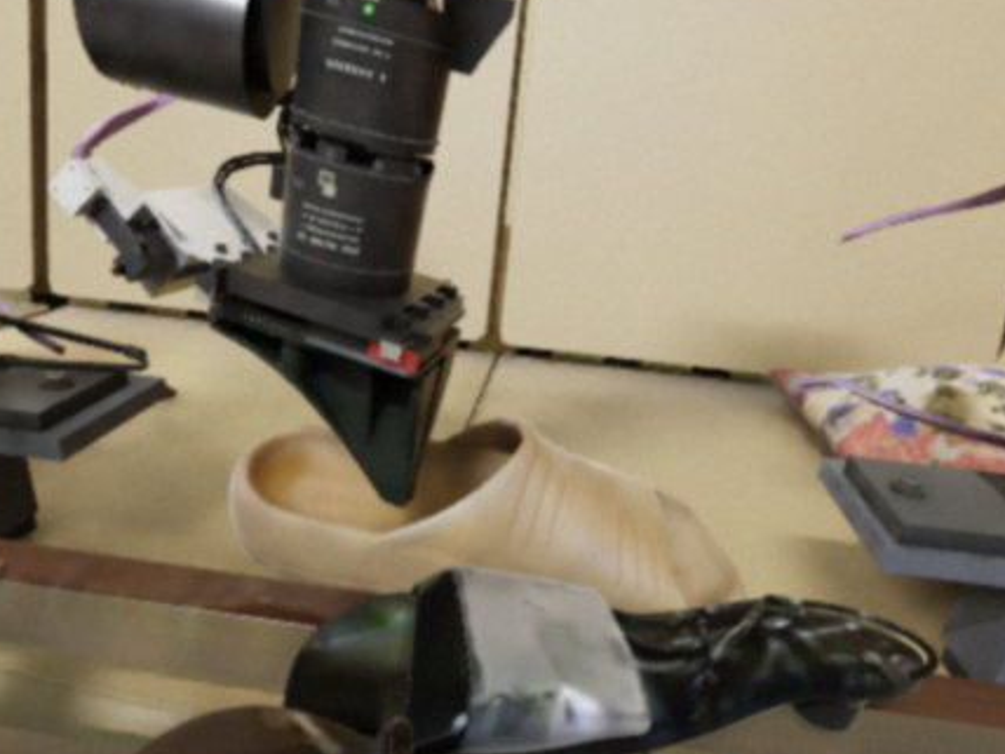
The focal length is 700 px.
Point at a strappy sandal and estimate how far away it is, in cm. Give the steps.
Location: (440, 665)
Edges: (295, 656), (863, 707)
Apparent size = sqrt((863 - 295)**2 + (707 - 656)**2) = 570 px
Actual size ~ 18.3 cm
Depth = focal length * actual size / apparent size = 700 * 18.3 / 570 = 22.5 cm
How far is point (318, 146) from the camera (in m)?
0.26
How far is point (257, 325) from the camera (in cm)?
29.4
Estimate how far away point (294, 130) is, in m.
0.26
